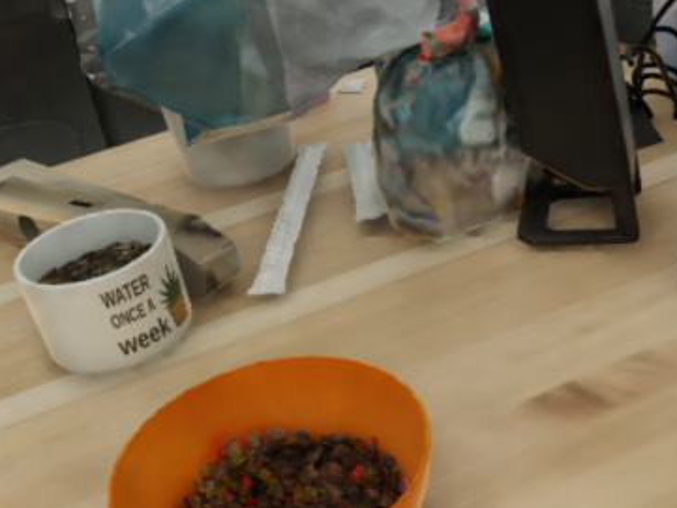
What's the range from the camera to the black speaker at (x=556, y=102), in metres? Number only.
0.53
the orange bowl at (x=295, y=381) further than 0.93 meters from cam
no
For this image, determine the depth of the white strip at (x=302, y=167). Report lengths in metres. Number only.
0.68
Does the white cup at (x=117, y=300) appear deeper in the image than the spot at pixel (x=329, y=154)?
no
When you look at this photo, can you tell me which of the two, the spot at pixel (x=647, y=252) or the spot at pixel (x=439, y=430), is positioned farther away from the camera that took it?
spot at pixel (x=647, y=252)
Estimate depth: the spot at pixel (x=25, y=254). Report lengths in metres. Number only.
0.55
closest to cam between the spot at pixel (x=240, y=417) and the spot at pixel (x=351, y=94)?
spot at pixel (x=240, y=417)
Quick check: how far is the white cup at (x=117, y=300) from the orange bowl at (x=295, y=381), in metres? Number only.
0.13
